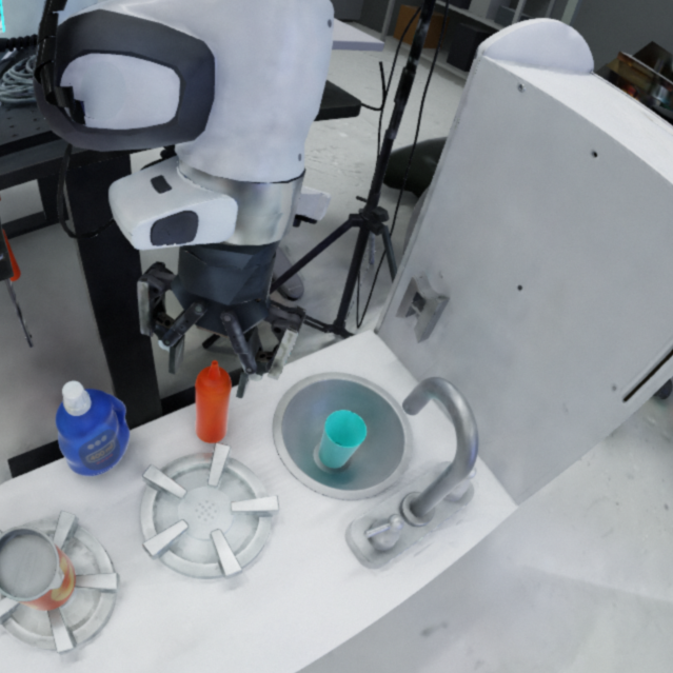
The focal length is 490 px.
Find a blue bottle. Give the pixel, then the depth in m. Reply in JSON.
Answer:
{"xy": [103, 434], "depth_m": 0.401}

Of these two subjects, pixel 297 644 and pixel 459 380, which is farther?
pixel 459 380

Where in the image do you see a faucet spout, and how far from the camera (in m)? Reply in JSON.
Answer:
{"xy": [451, 397], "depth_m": 0.399}

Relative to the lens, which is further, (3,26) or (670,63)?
(670,63)

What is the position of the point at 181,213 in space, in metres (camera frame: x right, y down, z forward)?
(-0.091, -0.075, 0.274)

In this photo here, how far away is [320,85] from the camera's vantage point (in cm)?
26.5

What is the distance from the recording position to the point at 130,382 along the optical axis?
30.90 inches

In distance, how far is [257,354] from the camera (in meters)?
0.420

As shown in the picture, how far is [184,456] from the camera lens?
46.8 centimetres

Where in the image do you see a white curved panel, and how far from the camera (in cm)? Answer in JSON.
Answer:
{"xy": [514, 41], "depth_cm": 38.0}

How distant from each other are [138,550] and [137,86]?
1.298 feet

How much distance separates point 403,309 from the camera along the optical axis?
0.561 meters

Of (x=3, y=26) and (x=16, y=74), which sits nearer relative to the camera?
(x=16, y=74)

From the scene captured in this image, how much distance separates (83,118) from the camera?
22.1 centimetres

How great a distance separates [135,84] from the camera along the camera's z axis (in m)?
0.215

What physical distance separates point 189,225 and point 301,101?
0.333ft

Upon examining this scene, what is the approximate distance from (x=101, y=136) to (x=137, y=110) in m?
0.026

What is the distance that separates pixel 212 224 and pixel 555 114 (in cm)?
28.5

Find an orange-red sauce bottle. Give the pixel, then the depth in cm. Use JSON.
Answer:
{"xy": [209, 427], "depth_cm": 47.4}

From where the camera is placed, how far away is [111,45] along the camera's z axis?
19.7cm

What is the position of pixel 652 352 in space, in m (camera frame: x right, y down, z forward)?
(0.261, 0.010, 0.344)
